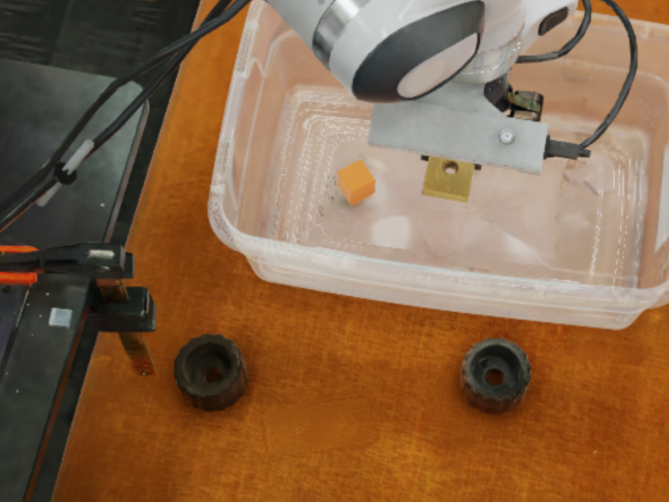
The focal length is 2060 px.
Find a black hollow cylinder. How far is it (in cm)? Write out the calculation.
Location: (198, 365)
Edges: (194, 338), (228, 406)
Size in pixels = sqrt((228 - 194)^2 + (406 - 338)^2) = 76 px
Real size ≈ 6.5 cm
Depth = focal length * real size / size in pixels = 2060 * 6.5 / 76 = 176.2 cm
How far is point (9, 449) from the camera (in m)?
1.430
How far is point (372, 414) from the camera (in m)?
1.760
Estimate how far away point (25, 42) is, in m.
2.492
